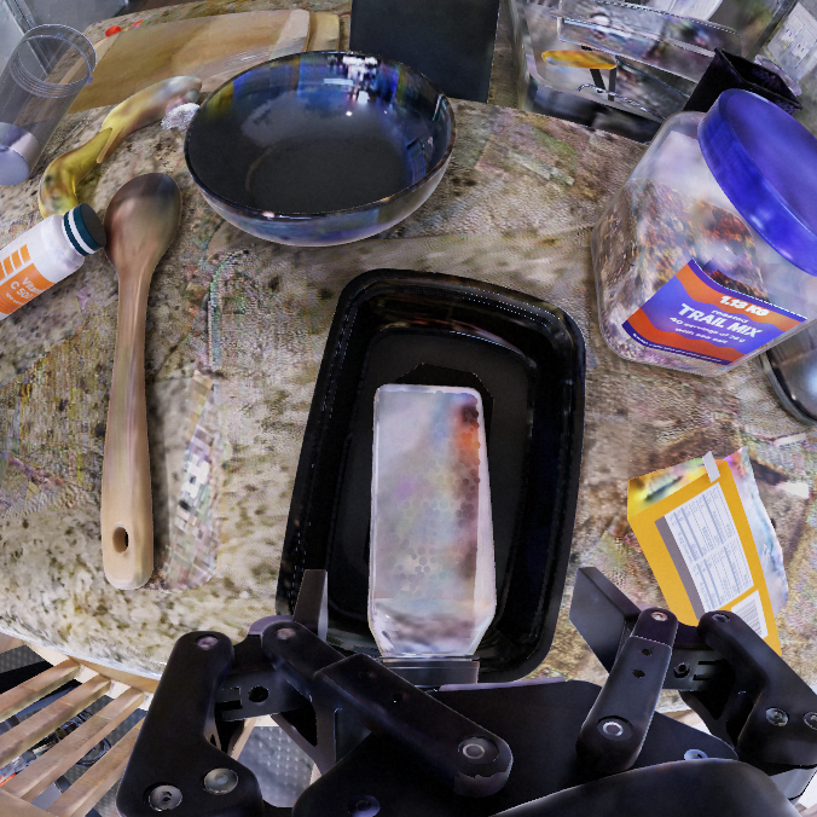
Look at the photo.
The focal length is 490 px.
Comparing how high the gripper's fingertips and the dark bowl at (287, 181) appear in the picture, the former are lower.
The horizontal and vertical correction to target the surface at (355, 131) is 3.7 cm left and 26.7 cm up.
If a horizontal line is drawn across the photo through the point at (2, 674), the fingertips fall above it.
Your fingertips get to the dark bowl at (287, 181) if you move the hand 8.9 cm left, 21.6 cm up and 20.2 cm forward.
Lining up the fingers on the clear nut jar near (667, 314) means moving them 14.3 cm right and 11.0 cm up.
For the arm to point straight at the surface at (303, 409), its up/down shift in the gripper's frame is 4.7 cm up.
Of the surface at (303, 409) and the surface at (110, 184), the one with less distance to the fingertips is the surface at (303, 409).
